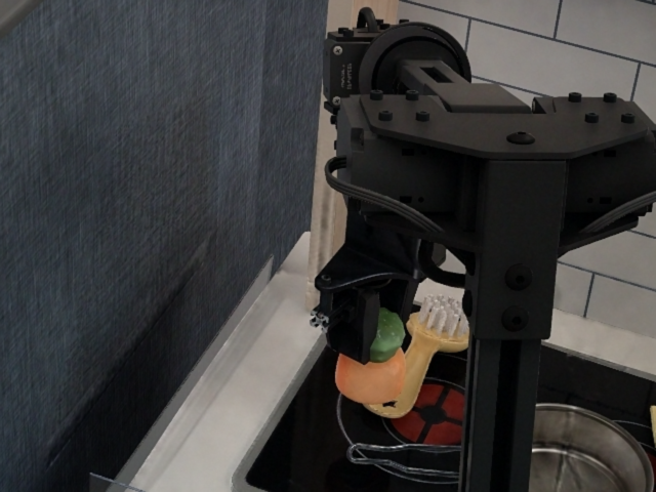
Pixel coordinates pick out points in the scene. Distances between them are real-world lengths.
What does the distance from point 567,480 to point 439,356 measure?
0.119 m

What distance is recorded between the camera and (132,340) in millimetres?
1114

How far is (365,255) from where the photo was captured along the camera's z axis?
889mm

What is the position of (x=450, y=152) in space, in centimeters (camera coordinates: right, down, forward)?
(3.9, -3.0, 55.9)

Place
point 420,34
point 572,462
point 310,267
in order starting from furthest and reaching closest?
point 310,267 > point 572,462 > point 420,34

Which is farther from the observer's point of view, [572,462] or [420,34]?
[572,462]

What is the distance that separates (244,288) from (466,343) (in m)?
0.330

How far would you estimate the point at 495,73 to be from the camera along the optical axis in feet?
3.281

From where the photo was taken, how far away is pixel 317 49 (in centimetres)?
131.5

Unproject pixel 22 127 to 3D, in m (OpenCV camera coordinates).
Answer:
(-0.154, -0.060, 0.873)

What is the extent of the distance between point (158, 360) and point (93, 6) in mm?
329

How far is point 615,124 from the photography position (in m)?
0.565

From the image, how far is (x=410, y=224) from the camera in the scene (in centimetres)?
55.9

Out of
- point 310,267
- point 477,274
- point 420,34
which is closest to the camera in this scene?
point 477,274

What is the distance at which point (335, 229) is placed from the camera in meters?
1.009

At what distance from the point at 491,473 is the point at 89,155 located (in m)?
0.445

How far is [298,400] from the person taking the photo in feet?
3.253

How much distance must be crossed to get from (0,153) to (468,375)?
0.362 m

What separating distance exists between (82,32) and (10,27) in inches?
3.39

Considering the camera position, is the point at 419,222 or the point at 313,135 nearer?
the point at 419,222

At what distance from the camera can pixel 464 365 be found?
102.5 centimetres

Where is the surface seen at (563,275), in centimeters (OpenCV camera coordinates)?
(14.4, 1.8, 106.3)

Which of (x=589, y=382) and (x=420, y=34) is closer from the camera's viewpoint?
(x=420, y=34)
